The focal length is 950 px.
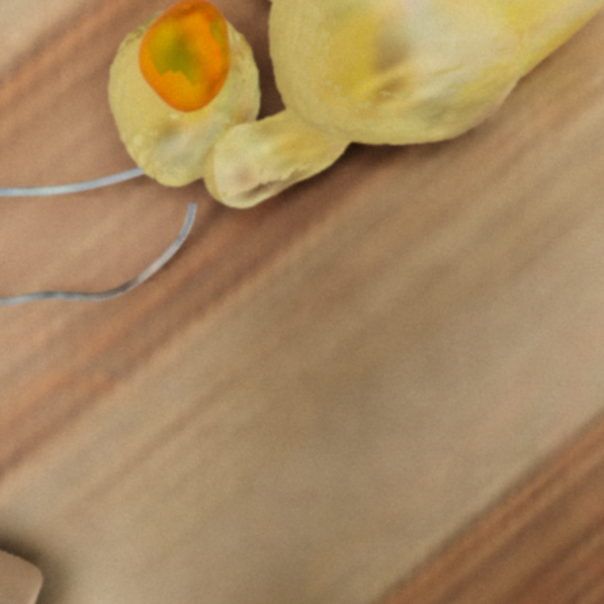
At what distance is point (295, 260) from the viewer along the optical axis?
177 mm

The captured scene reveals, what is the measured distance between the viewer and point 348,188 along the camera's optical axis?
0.177 meters

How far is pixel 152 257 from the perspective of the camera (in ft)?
0.577

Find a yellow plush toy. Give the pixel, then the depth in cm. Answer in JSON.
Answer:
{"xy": [360, 31], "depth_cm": 14.2}

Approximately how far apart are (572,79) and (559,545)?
0.283ft

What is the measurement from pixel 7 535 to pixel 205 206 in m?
0.070

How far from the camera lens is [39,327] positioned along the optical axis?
0.175 meters

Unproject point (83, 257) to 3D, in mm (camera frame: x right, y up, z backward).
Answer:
(-41, 8, -175)

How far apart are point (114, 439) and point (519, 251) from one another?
3.25 inches

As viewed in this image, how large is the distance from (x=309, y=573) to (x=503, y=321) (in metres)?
0.058

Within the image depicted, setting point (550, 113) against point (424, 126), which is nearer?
point (424, 126)

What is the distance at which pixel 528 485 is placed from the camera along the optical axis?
0.580ft

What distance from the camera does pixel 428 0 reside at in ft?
0.466

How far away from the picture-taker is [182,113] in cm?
15.3

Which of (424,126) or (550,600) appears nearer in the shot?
(424,126)

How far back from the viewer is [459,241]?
0.178 meters

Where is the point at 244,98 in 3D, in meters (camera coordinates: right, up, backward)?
(-0.010, 0.034, -0.159)
